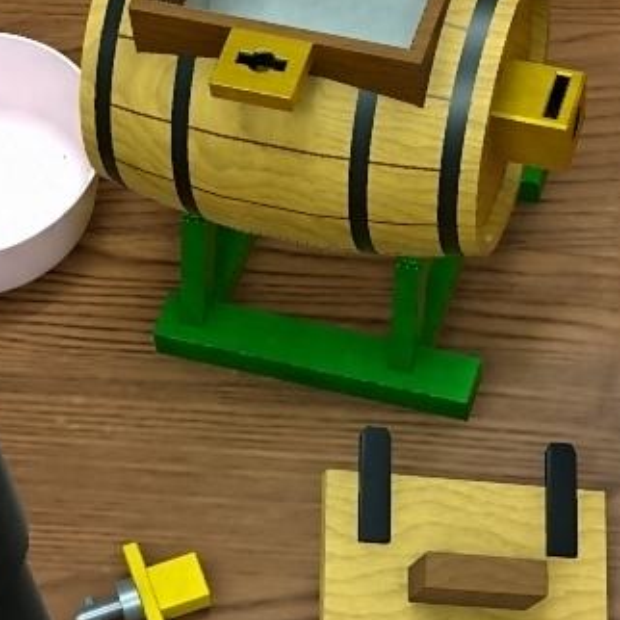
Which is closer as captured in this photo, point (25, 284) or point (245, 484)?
point (245, 484)

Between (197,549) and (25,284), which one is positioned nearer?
(197,549)

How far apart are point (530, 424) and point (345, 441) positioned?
0.074 metres

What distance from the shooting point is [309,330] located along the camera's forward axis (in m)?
1.005

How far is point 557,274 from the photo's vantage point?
3.379ft

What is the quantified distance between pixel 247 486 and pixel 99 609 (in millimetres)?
82

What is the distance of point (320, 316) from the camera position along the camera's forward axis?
102.6 cm

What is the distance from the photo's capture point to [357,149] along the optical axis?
88.7 cm

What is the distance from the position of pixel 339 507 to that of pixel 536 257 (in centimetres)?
17.8

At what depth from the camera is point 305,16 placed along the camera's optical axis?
0.995 m

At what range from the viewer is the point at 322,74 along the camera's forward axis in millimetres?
880

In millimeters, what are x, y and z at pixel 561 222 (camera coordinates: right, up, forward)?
(105, 37, 1045)

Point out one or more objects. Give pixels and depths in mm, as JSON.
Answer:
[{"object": "yellow knob", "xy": [151, 605], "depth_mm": 938}, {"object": "churn", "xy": [201, 39], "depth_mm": 885}]

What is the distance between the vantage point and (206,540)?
0.970m

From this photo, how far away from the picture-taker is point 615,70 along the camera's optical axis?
3.574ft

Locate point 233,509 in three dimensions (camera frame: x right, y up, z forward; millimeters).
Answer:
(-30, -78, 977)

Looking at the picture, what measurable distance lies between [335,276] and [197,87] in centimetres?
16.4

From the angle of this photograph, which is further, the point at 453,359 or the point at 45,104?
the point at 45,104
